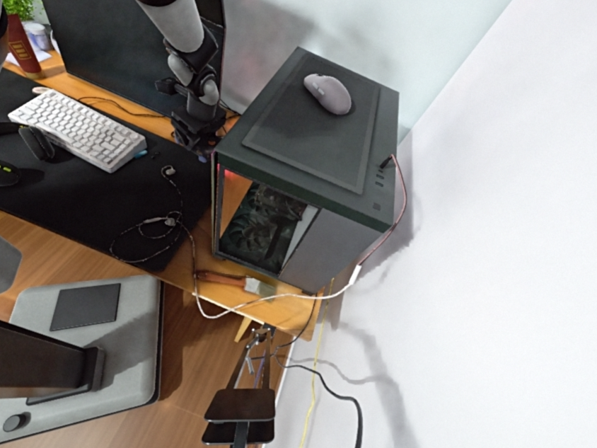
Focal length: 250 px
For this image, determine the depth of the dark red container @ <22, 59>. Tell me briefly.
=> Close to 726mm.
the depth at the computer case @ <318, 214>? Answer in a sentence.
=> That's 401mm.
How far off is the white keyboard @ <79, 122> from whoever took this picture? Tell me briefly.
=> 699mm from the camera.
